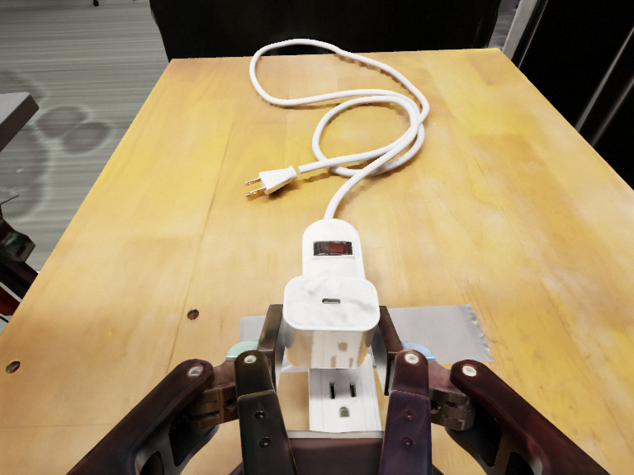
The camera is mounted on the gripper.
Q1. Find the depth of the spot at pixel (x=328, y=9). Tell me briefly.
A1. Maybe 58.9 cm.

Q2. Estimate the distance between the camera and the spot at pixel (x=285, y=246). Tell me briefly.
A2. Roughly 32.0 cm.

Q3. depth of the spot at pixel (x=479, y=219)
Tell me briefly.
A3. Roughly 33.6 cm from the viewpoint.

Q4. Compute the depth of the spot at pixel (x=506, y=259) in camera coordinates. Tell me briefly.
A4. The camera is 30.4 cm from the spot at pixel (x=506, y=259).

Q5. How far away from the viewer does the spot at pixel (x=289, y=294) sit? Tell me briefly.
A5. About 14.9 cm from the camera.

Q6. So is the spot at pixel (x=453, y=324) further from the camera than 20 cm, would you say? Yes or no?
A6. yes

